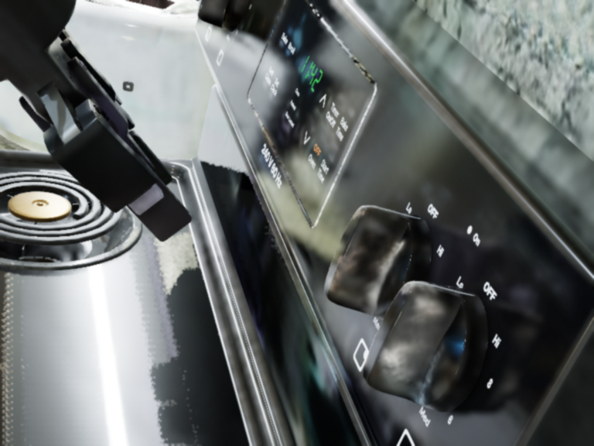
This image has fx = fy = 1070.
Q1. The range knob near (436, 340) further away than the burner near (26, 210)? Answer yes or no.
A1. No

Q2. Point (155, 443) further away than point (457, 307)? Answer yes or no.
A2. Yes

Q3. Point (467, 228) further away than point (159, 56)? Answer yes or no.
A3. No

